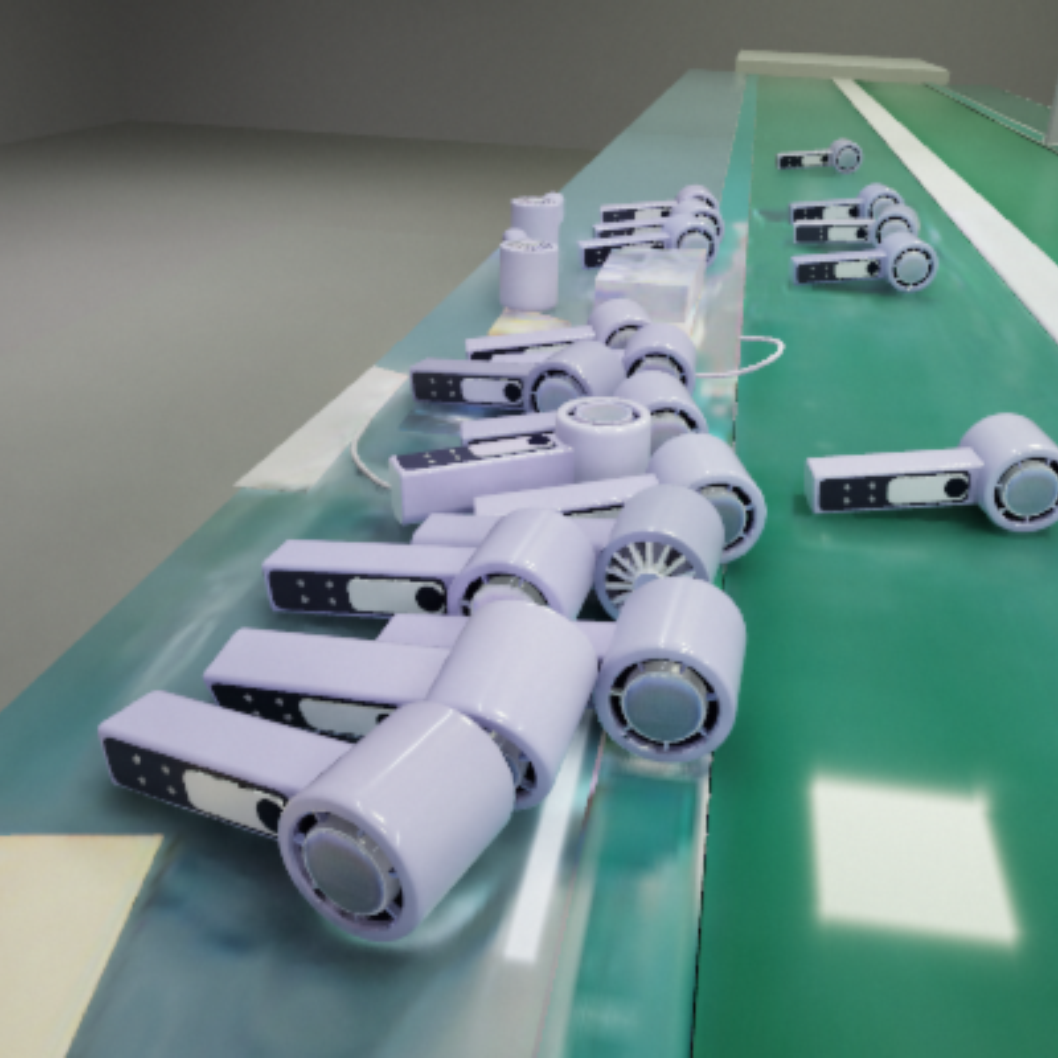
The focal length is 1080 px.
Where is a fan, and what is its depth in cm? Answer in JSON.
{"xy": [667, 651], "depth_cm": 41.0}
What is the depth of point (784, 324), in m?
1.05
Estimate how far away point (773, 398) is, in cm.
85.6
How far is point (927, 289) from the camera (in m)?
1.21
